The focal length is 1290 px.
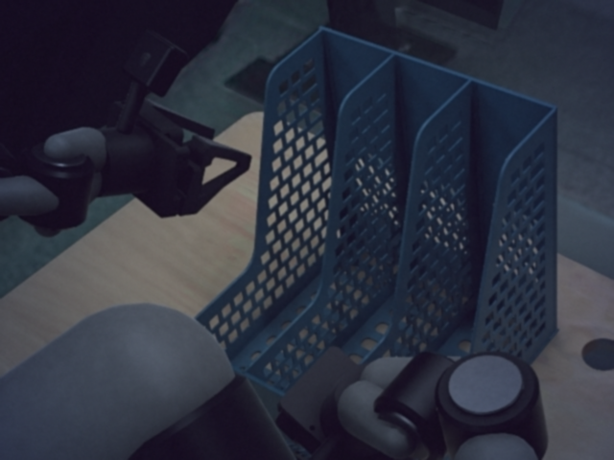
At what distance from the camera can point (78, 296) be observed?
4.516ft

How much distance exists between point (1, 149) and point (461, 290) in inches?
20.51

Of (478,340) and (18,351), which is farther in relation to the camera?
(18,351)

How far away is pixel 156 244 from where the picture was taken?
141.9 cm

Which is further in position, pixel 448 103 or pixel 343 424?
pixel 448 103

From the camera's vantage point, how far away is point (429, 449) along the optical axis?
0.826 m

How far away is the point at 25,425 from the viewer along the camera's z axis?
491mm

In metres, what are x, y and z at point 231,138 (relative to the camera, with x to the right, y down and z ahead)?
(-0.090, -0.109, 1.538)

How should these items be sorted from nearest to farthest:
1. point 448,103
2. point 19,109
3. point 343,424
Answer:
point 343,424 → point 448,103 → point 19,109

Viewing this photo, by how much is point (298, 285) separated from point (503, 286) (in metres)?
0.210

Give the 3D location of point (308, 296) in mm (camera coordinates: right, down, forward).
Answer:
(1, 69, 1326)

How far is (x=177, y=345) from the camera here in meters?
0.510

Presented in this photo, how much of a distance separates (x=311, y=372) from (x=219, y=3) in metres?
1.952

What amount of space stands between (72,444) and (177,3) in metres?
2.241

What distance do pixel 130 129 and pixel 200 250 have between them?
359mm

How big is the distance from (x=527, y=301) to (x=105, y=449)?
2.391 feet

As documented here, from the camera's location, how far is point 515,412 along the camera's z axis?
30.03 inches

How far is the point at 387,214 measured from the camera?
1.245m

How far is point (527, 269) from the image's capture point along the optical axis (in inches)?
44.86

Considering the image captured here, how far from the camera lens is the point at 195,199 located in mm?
1085

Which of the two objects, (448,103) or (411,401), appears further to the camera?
(448,103)

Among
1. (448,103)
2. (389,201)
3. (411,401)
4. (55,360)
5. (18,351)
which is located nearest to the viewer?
(55,360)

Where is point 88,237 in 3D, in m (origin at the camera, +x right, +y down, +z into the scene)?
(-0.244, 0.008, 1.444)
